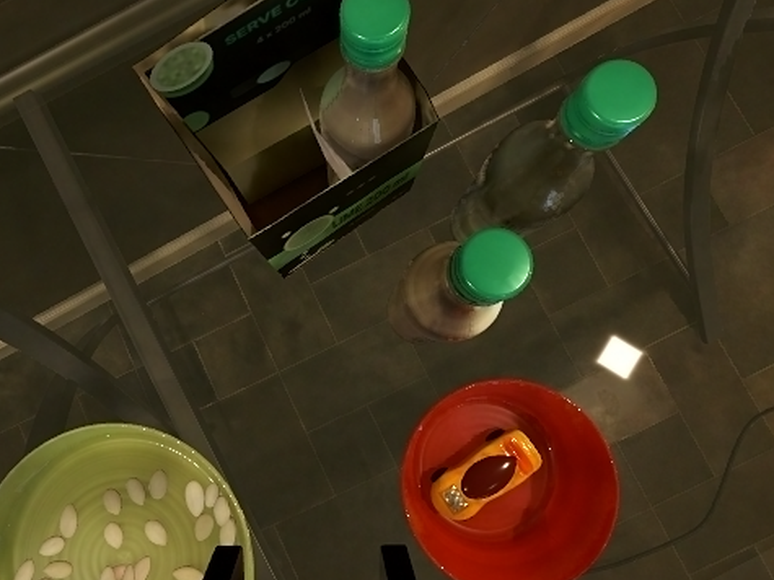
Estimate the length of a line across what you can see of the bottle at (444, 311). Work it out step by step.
Real size ≈ 4.4 cm
Opposite edges: (410, 262), (464, 340)
Size in the image = √((464 − 410)² + (340 − 262)²) = 95 px
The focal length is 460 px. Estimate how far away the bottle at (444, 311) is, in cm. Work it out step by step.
Depth = focal length × real size ÷ size in the image = 460 × 4.4 ÷ 95 = 21.3 cm
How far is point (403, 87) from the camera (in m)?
0.214
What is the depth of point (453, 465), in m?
0.305
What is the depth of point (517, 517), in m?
0.299
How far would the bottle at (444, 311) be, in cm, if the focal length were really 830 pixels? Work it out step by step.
Depth = focal length × real size ÷ size in the image = 830 × 4.4 ÷ 95 = 38.4 cm
